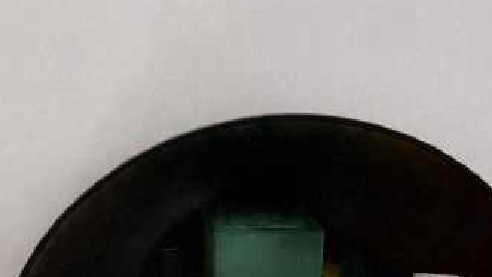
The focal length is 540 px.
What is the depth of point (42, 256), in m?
0.161
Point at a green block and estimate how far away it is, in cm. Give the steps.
Position in the image: (283, 264)
Edges: (204, 257), (322, 257)
Size in pixels = 322 − 204 = 118 px
Real size ≈ 4.3 cm
Depth = focal length × real size ÷ size in pixels = 540 × 4.3 ÷ 118 = 19.7 cm
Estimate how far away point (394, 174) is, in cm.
18.3
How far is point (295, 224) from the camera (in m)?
0.184
